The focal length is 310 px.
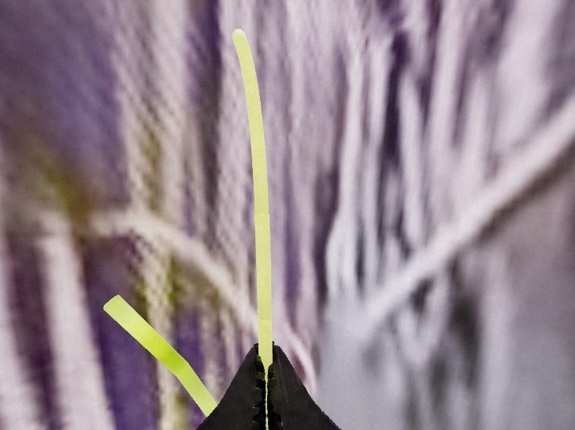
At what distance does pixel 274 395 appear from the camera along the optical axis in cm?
5.9

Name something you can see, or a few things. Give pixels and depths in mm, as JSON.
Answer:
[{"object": "green runner", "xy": [194, 388], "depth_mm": 117}]

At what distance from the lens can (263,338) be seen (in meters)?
0.07

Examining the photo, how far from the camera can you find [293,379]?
6.5 cm

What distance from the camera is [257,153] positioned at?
80 mm

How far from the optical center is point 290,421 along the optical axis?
0.162ft

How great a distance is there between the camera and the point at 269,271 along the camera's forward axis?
0.07 m

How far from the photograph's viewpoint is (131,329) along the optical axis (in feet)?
0.35

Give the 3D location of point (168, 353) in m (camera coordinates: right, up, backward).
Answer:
(-0.048, -0.057, -0.112)

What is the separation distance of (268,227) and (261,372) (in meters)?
0.04

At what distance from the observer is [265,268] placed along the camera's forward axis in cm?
7.4

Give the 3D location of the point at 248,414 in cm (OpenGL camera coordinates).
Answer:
(-0.7, -3.8, -5.1)
